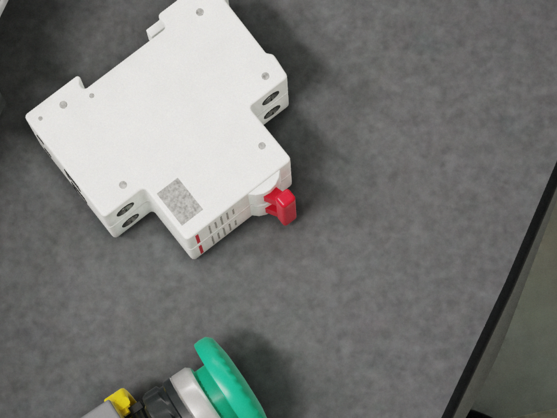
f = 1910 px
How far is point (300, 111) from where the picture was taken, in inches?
26.9 in
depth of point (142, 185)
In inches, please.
25.2 in
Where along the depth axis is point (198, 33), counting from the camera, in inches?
25.7 in
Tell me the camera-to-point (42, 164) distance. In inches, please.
26.9 in
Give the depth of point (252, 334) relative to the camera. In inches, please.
26.3 in
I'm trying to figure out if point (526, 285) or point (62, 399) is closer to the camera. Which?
point (62, 399)
